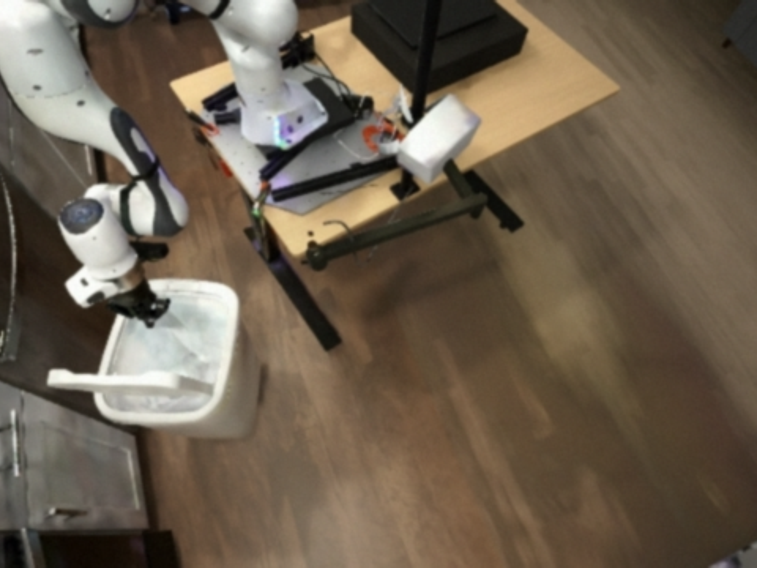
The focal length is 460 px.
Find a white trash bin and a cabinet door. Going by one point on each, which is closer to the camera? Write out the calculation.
White trash bin: pixel (197, 376), depth ≈ 139.3 cm
Cabinet door: pixel (101, 467), depth ≈ 125.1 cm
Comparison: 125.1 < 139.3
Closer: cabinet door
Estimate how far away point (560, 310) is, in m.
2.052
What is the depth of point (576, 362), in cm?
194.3
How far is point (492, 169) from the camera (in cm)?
239.7
